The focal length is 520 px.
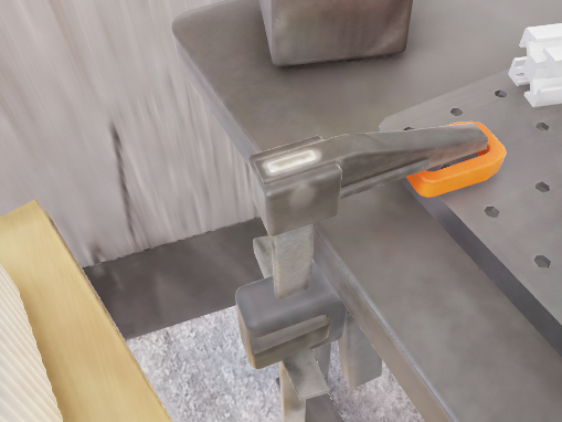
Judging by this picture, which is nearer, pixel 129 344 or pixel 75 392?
pixel 75 392

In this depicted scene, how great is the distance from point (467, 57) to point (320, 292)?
0.487 ft

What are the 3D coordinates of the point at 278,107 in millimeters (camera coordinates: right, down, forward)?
(-1, -51, 256)

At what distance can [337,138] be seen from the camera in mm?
177

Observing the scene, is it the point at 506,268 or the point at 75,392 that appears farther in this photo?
the point at 75,392

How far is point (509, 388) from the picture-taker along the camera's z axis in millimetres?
167

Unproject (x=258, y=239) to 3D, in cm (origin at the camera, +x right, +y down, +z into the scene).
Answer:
(-1.2, 1.5, 27.3)

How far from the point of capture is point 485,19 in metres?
0.299

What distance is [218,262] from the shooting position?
0.883 meters

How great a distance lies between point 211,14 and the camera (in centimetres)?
31.0

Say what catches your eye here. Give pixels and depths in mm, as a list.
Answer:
- clamp (272, 314): 229 mm

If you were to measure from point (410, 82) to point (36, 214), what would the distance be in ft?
0.808

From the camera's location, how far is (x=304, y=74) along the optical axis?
272 millimetres

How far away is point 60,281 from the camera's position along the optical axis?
30.7 centimetres

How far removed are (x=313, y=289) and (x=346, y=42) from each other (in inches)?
4.99

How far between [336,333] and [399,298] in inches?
3.23

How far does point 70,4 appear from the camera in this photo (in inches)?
19.03

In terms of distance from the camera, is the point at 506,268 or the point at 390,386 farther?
the point at 390,386
